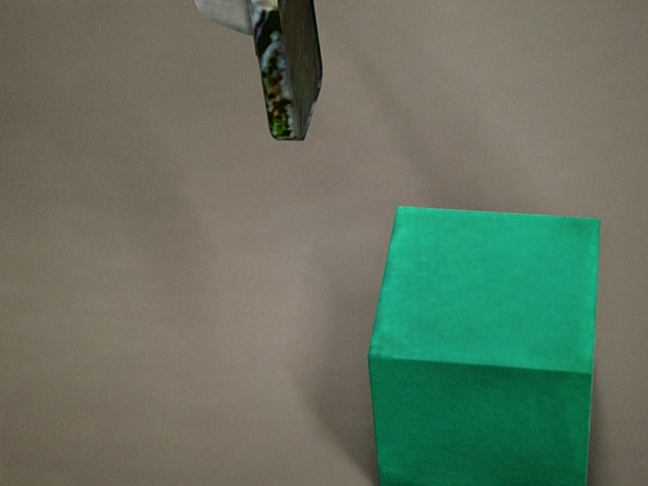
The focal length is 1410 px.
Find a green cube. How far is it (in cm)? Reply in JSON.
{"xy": [496, 330], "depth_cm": 31.0}
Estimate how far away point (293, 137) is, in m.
0.288
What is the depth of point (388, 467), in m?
0.336
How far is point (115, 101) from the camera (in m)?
0.464
